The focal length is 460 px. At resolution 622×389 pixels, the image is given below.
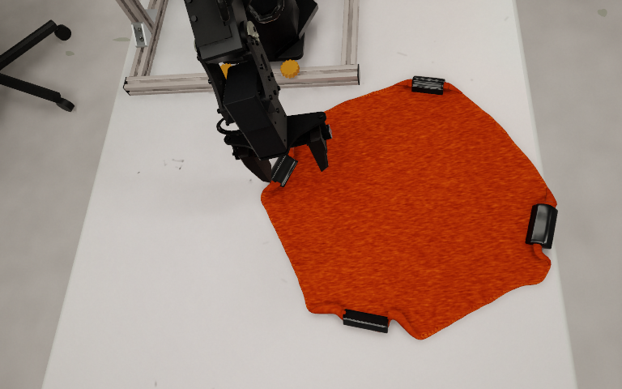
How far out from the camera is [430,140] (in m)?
0.564

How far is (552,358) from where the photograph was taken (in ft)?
1.483

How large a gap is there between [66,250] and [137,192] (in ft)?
3.342

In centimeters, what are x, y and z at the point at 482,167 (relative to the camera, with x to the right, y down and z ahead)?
(20.3, -3.2, 53.9)

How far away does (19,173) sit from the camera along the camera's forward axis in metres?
1.609

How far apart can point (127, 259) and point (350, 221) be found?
11.25 inches

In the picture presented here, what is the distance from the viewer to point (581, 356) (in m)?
1.088

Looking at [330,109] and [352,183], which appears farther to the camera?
[330,109]

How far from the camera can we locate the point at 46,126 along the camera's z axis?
1674mm

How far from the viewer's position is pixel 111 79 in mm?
1707

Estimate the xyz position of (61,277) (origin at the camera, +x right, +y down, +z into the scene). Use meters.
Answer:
(-0.775, 0.258, 1.418)

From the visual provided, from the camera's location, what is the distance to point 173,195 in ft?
1.976

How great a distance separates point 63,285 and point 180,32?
3.399 feet

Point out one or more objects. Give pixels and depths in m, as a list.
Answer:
- orange cloth [470,218]: 0.518 m

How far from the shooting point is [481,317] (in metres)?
0.478

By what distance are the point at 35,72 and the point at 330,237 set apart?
1.755 m

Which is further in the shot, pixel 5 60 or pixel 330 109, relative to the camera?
pixel 5 60

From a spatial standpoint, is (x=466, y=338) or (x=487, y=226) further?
(x=487, y=226)
